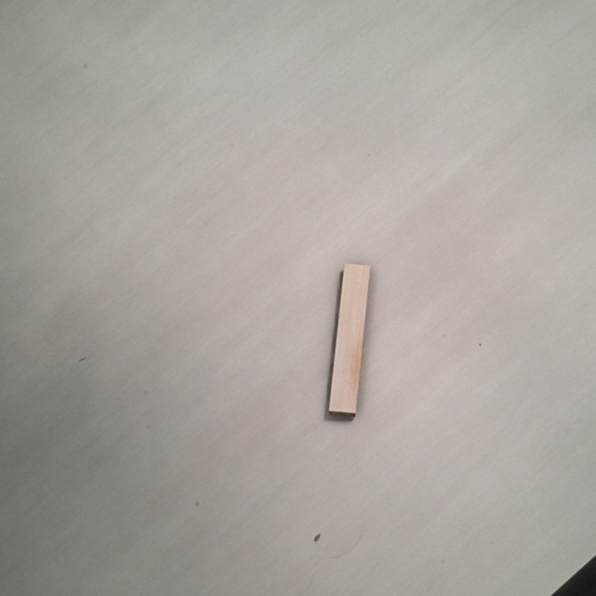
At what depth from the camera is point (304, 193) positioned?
5.556ft

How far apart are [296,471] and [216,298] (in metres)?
0.135

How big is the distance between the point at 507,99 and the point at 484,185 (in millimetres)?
68

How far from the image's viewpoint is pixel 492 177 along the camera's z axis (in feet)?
5.559

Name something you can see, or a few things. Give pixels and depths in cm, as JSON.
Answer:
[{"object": "plain wooden stick", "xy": [352, 319], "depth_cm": 164.8}]

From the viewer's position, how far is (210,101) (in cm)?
172.3

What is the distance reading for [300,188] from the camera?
5.561 feet

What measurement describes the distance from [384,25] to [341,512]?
361 mm

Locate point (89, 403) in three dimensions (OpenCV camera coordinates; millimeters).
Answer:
(-138, 70, 1638)

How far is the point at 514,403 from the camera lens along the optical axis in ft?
5.347

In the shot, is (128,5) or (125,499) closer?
(125,499)

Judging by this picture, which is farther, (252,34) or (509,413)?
(252,34)

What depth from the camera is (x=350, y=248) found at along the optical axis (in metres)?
1.677

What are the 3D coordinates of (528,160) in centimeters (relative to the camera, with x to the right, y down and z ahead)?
(15.8, -9.4, 169.9)

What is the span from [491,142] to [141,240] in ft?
0.820

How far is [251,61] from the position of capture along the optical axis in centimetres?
173.5

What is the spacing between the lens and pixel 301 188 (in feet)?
5.561

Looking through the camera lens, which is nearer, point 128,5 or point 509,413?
point 509,413
